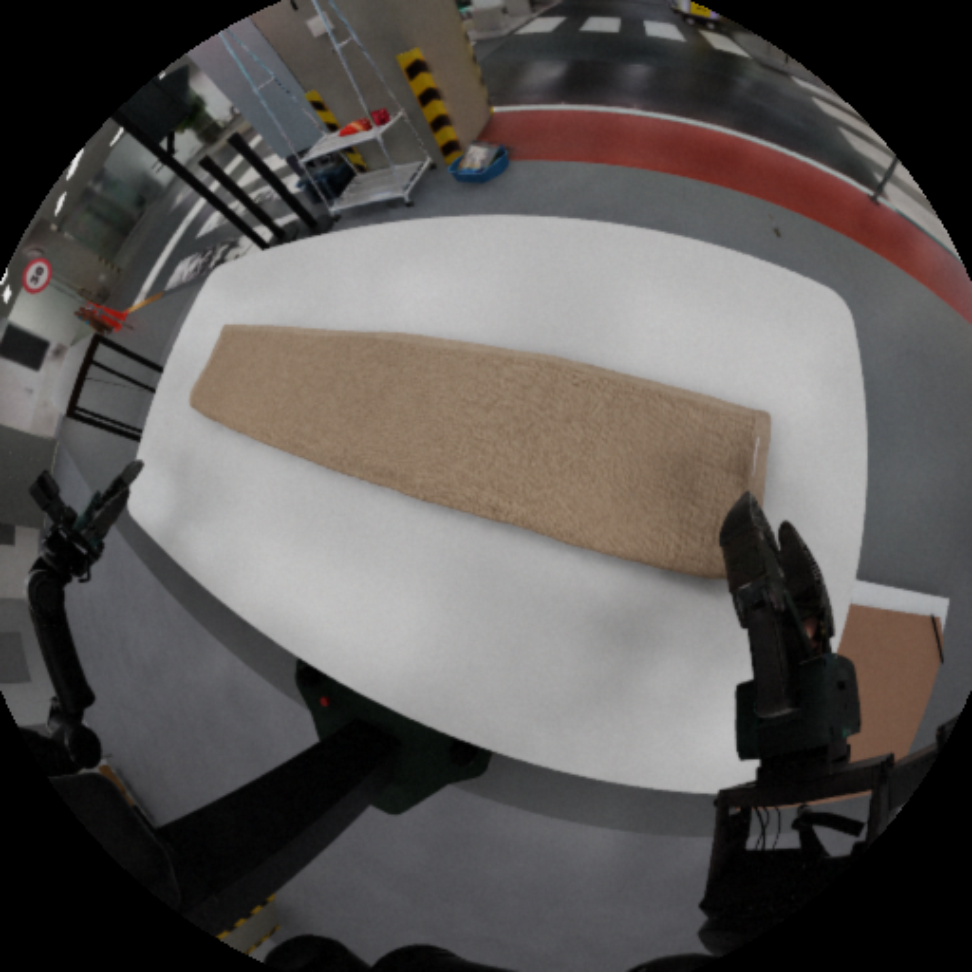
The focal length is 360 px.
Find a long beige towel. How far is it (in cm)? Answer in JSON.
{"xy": [657, 504], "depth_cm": 28.1}
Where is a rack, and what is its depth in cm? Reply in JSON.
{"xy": [376, 133], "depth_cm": 105.3}
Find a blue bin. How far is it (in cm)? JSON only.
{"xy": [481, 175], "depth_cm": 136.2}
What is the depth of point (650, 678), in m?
0.266
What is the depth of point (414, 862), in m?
0.944
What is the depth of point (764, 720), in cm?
12.0
